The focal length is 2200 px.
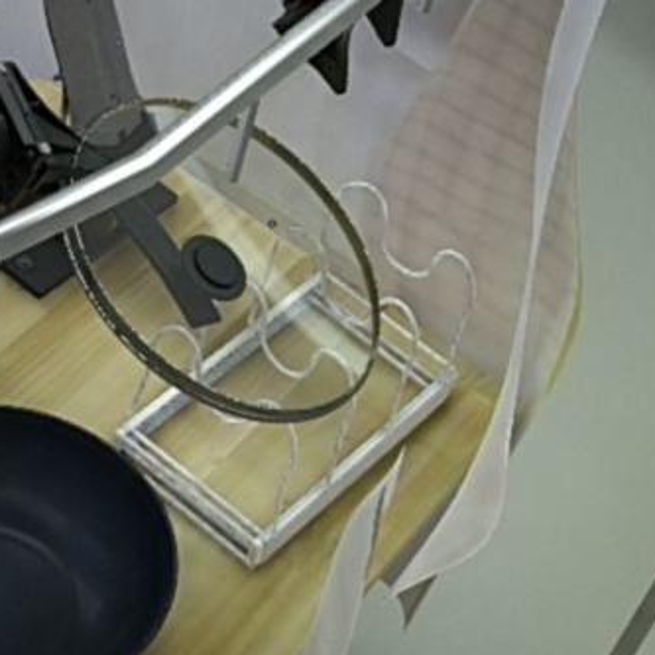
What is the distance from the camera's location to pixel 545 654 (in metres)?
2.93

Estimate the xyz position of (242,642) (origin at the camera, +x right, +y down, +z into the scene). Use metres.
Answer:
(-0.075, 0.279, 1.935)

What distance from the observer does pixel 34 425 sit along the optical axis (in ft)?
6.39

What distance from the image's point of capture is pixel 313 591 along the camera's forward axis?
1.99 metres

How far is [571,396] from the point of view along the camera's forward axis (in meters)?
3.25

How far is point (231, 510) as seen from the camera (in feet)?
6.51

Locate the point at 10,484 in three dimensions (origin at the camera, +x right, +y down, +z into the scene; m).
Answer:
(-0.284, 0.141, 1.963)

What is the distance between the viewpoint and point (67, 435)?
1948mm

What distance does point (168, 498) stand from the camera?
200.8cm

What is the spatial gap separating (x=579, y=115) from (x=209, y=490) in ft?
5.99

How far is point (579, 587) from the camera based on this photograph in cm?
301.7

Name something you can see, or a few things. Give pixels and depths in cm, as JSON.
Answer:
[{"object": "white wire dish rack", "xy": [353, 467], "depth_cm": 205.3}]
